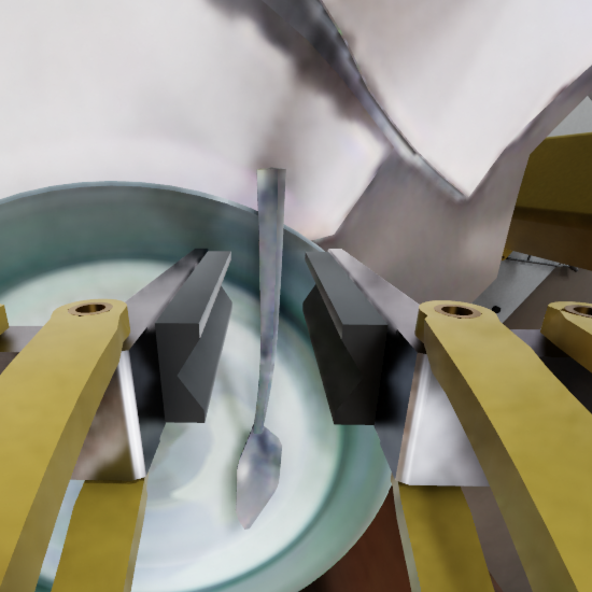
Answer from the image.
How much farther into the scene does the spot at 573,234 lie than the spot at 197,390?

56.3 centimetres

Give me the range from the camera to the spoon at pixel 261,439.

19.9 centimetres

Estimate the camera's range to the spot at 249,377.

19.1 centimetres

